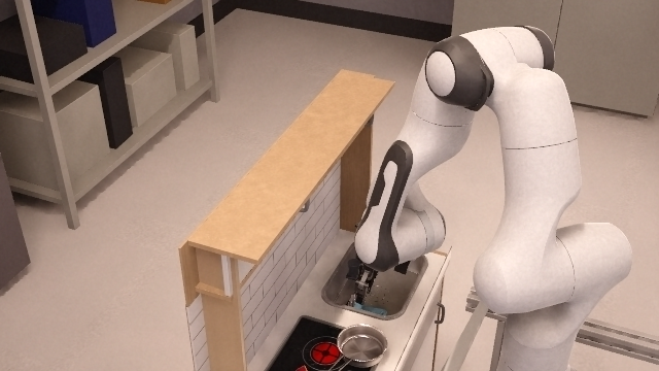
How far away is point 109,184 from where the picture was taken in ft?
9.851

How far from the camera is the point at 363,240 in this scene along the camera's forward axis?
56.25 inches

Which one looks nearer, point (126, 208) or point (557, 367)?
point (557, 367)

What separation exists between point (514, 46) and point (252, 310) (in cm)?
69.7

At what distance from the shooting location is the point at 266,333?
63.45 inches

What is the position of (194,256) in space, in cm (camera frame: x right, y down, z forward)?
(-21.2, 11.0, 124.0)

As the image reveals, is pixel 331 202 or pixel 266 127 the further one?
pixel 266 127

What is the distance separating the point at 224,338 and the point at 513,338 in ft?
1.549

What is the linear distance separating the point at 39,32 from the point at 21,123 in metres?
0.309

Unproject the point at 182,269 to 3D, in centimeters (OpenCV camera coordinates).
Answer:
(-22.5, 12.9, 121.7)

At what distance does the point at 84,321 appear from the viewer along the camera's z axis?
240.6cm

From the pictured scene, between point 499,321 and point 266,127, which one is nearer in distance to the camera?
point 499,321

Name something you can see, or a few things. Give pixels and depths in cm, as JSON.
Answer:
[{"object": "silver pot", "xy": [368, 345], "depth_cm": 159.3}]

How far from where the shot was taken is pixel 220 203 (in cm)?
128.8

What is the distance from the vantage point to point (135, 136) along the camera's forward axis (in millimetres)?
3081

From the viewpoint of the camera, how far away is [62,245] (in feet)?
8.866

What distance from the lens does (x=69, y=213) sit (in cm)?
273.6

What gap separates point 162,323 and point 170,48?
134.8cm
